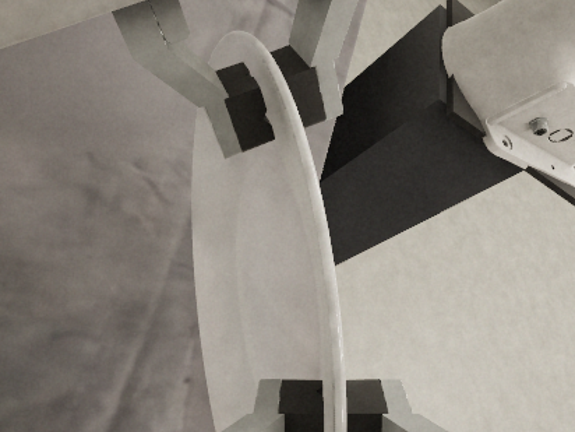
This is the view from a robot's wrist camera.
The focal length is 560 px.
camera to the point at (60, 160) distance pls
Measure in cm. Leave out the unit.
30
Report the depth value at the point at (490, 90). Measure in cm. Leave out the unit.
51
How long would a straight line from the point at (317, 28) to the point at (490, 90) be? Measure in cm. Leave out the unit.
43
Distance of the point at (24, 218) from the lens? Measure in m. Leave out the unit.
0.27
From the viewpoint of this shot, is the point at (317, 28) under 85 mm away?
Nope.
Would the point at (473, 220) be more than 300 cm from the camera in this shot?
Nope.
